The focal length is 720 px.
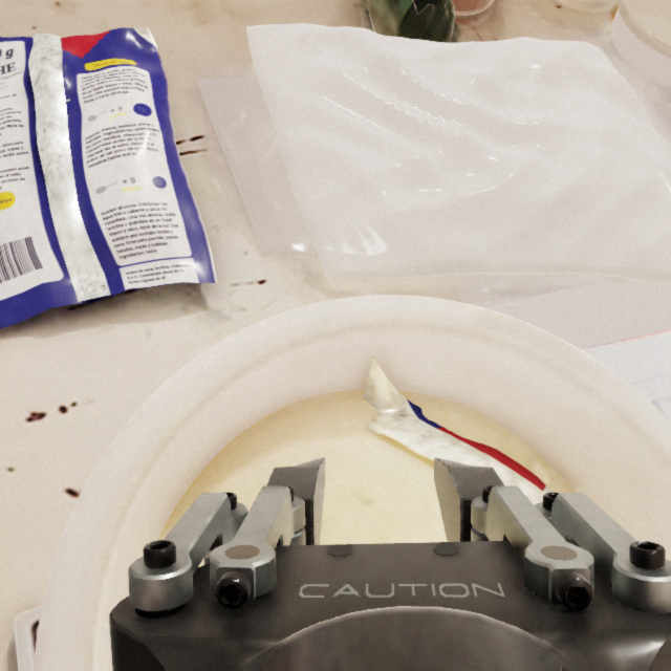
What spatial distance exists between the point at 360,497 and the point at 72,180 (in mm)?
264

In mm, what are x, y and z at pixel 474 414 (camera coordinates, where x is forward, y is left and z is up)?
(342, -66, -38)

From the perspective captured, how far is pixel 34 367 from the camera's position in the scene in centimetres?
39.5

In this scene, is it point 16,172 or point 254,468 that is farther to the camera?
point 16,172

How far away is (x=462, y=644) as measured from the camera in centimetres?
8.0

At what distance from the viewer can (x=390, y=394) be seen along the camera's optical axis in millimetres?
329

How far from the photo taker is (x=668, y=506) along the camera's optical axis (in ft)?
0.98

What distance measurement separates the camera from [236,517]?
0.16m

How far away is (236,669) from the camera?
0.321 feet

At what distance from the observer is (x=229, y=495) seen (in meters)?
0.16

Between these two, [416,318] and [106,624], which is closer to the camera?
[106,624]

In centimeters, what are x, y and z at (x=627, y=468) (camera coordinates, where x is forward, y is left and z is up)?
(31.0, -12.6, -5.7)

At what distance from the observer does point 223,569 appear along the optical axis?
114 mm

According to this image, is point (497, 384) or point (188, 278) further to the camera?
point (188, 278)

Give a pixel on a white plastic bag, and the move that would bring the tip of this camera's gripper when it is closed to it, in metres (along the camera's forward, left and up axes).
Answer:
(491, 131), offset (0.270, -0.094, 0.184)

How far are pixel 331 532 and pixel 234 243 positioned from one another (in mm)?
241

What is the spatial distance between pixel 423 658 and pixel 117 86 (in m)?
0.44

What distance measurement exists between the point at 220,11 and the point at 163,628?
0.56 m
